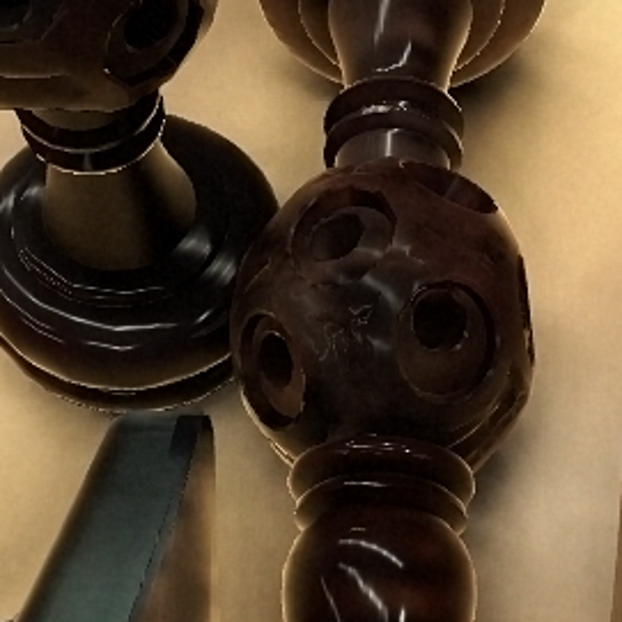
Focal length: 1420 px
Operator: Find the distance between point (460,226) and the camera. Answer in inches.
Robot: 4.6 in.
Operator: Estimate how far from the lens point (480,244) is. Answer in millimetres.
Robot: 116 mm.
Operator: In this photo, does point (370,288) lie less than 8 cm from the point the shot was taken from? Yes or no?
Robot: No.
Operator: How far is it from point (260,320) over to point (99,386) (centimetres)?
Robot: 2.0 cm.
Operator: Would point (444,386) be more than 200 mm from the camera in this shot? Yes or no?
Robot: No.
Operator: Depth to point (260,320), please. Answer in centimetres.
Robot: 12.0 cm.
